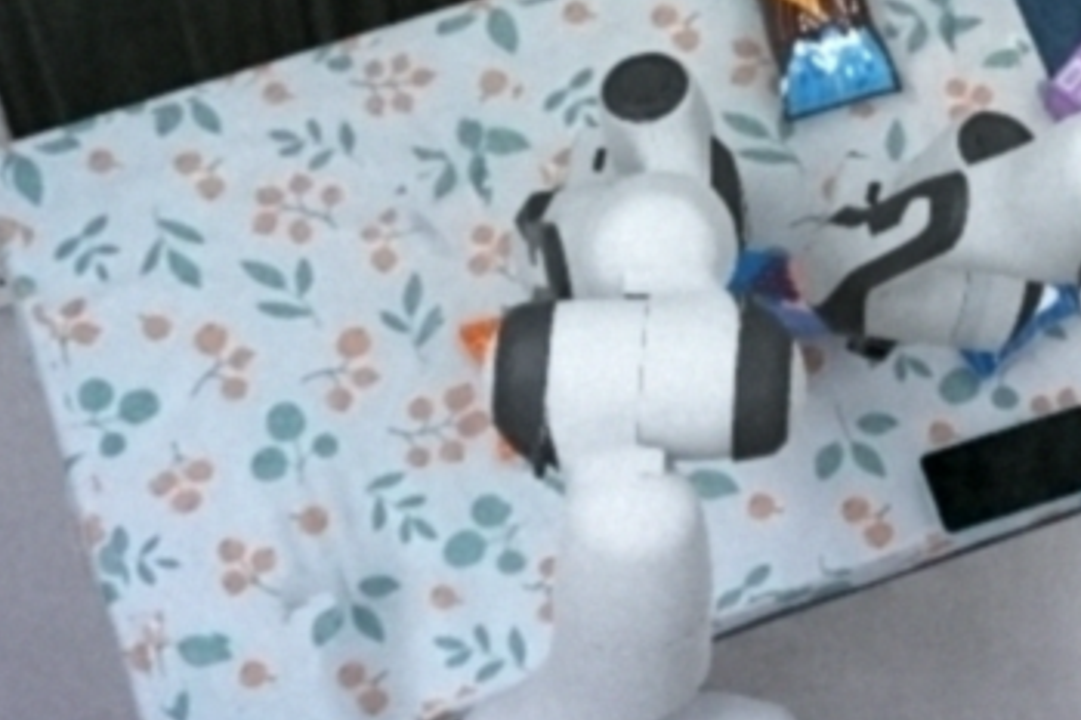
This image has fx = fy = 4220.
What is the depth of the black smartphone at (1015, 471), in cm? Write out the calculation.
Physical size ≈ 7.7 cm
Edges: (1001, 426), (1029, 512)
Size in the image = √((1029 - 1001)² + (512 - 426)²) = 90 px
Distance from the camera = focal length · physical size / size in the image = 4220 · 7.7 / 90 = 361.0 cm
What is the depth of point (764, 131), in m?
3.657
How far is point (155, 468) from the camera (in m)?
3.472
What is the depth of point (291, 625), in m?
3.412
